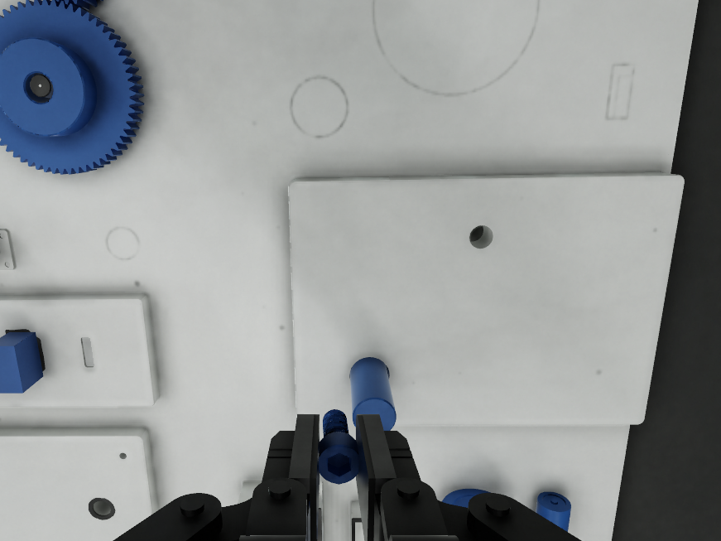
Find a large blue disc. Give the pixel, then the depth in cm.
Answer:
(64, 144), 20.5 cm

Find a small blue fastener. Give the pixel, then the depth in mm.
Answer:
(334,458), 157 mm

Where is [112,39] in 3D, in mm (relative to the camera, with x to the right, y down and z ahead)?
(-93, -86, 200)

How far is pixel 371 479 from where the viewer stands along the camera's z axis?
0.126 metres

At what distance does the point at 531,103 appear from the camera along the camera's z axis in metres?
0.220

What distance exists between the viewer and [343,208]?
8.34 inches

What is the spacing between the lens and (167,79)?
0.691 feet

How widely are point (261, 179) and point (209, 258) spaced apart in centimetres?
4.1

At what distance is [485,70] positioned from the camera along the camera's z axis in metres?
0.216

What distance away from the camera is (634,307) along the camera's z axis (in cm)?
22.7

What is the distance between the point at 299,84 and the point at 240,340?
0.362 feet

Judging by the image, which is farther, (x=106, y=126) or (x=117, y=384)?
(x=117, y=384)

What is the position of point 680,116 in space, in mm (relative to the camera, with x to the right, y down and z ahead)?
(127, -61, 230)

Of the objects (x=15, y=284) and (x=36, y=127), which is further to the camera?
(x=15, y=284)

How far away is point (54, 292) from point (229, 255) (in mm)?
80

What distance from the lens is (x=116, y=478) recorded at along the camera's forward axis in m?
0.242

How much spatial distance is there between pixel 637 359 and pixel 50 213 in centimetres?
25.4

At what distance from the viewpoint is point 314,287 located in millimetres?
219
